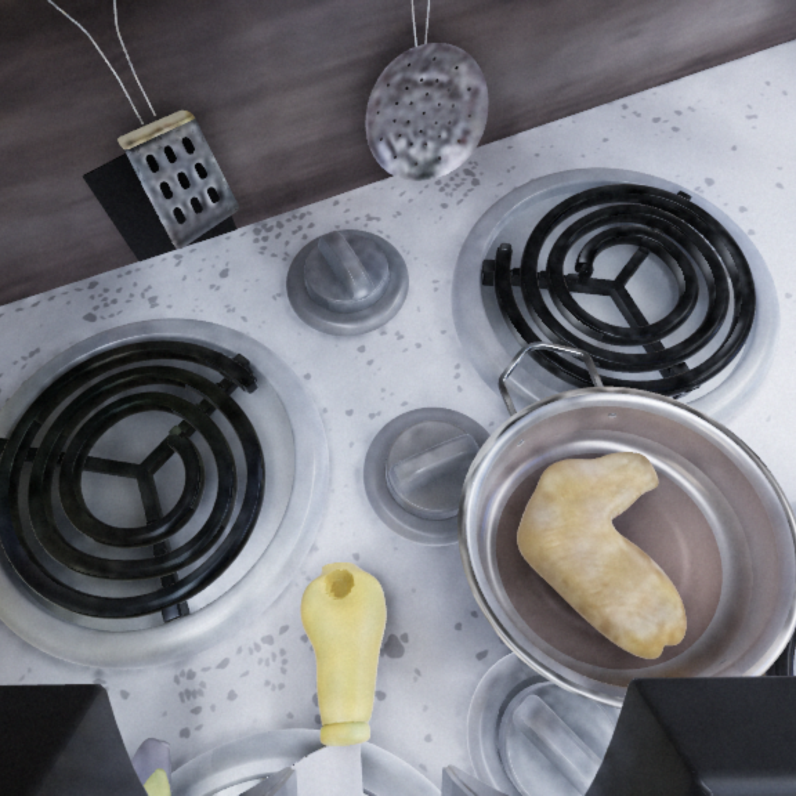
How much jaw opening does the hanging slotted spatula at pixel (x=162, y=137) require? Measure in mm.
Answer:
Looks like 28 mm.
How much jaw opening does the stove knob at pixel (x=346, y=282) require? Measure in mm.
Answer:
Looks like 37 mm.
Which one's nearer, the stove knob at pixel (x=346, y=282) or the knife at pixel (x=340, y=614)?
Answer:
The knife is nearer the lens.
